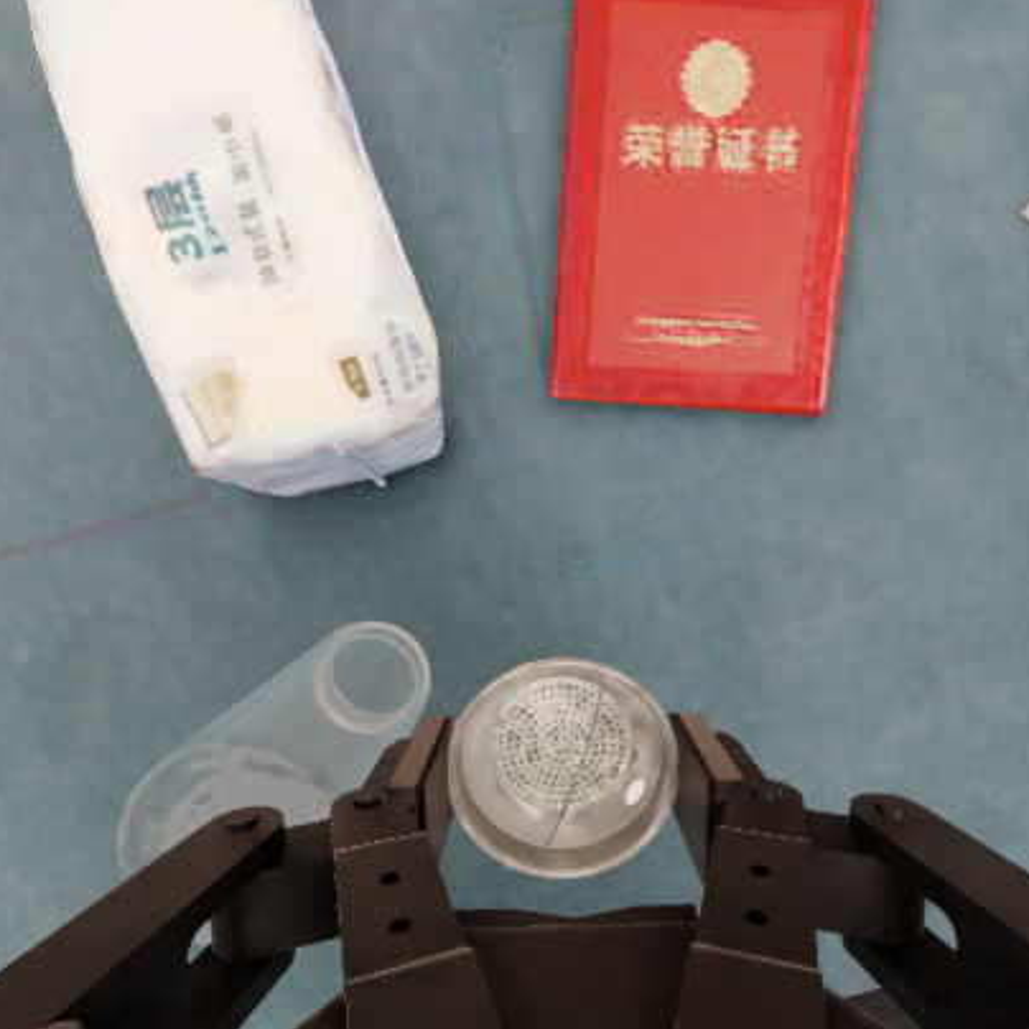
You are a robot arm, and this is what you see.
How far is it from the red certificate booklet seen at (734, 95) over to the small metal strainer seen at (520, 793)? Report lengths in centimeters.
roughly 36.6 centimeters

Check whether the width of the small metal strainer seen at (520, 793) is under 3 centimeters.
no

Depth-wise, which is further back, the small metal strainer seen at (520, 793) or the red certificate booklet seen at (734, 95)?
the red certificate booklet

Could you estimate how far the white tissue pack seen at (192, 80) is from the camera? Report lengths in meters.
roughly 0.246 meters

